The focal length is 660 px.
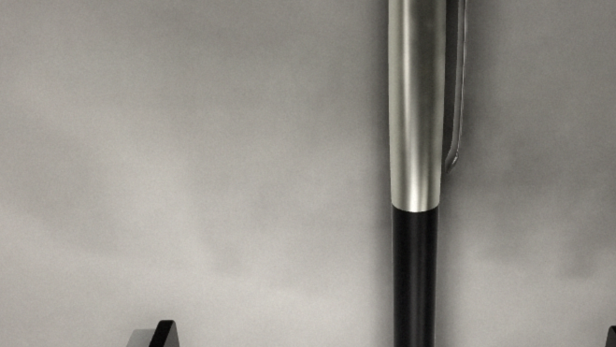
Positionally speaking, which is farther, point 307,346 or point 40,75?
point 307,346

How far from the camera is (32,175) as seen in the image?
13.2 centimetres

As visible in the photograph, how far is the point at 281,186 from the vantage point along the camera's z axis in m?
0.129

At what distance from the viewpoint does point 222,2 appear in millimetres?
115

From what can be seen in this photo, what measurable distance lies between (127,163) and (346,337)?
2.32 inches

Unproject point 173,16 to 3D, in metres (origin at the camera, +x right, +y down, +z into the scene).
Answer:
(-0.023, -0.027, 0.117)

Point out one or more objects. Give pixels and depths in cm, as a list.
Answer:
- pen (412, 296): 12.7 cm

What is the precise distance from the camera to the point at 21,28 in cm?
12.0

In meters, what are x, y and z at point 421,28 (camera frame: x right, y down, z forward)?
(0.018, -0.023, 0.105)

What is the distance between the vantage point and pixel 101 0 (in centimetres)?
11.7

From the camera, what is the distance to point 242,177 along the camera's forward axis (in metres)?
0.129

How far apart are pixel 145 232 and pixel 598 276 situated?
0.307 feet

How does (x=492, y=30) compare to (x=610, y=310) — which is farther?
(x=610, y=310)

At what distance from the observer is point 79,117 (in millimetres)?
126

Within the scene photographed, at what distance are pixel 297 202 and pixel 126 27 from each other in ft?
0.146

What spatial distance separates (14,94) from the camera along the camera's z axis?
12.5 cm
